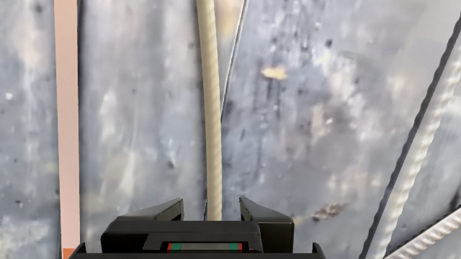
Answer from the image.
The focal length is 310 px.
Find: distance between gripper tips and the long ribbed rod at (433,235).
188 millimetres
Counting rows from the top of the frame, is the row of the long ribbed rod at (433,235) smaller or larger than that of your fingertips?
larger
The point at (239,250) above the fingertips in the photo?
no
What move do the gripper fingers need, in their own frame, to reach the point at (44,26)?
left: 104 millimetres, then up: 120 millimetres, then forward: 8 millimetres
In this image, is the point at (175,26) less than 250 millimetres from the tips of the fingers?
yes
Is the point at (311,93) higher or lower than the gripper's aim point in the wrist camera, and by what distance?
up: 75 millimetres
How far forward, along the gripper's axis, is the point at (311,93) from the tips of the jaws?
30 millimetres
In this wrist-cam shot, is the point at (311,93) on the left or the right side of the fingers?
right
